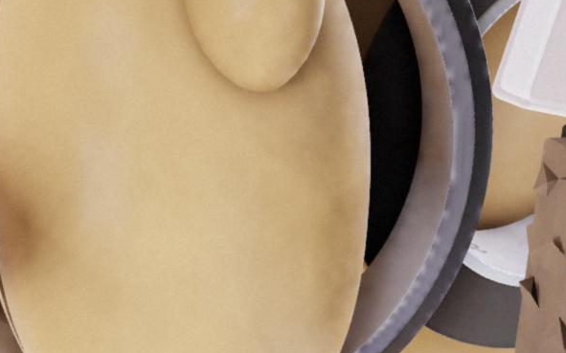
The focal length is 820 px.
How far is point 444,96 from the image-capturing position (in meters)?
0.096

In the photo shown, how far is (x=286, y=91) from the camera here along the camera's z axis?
0.069m

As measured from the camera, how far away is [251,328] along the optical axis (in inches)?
2.84

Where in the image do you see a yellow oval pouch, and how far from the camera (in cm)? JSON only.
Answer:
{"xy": [128, 191], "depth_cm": 6.7}

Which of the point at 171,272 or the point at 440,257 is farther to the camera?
the point at 440,257

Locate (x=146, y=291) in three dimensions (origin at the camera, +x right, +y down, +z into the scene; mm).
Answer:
(-12, 10, 69)

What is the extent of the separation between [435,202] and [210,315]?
40mm

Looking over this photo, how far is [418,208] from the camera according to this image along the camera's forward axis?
10.6cm

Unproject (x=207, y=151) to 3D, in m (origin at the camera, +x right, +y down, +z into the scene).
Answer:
(-0.006, -0.002, 0.066)

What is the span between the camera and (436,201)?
0.329ft

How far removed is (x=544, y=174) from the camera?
0.252ft

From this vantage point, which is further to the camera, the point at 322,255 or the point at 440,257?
the point at 440,257

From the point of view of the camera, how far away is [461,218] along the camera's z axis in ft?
0.320

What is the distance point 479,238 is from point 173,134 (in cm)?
8.4

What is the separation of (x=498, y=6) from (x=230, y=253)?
59mm

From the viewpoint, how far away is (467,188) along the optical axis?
9.7cm

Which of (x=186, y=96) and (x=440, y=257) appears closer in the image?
(x=186, y=96)
